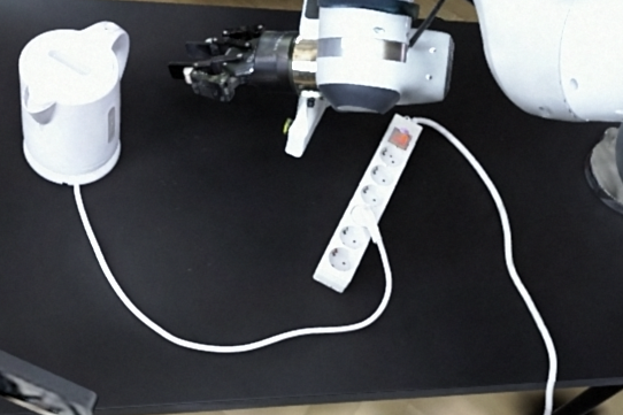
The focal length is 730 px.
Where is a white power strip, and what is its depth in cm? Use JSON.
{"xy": [351, 247], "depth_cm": 107.2}
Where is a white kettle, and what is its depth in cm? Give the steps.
Position in the image: (72, 113)
Edges: (74, 30), (74, 175)
Apparent span = 175 - 30 = 145 px
Real span ≈ 19.5 cm
Depth = focal length * real span / apparent span = 730 * 19.5 / 145 = 98.2 cm
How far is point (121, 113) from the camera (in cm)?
112.6
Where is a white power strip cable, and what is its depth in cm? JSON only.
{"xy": [509, 263], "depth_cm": 113.4}
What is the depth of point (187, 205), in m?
1.08
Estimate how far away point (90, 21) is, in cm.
119.7
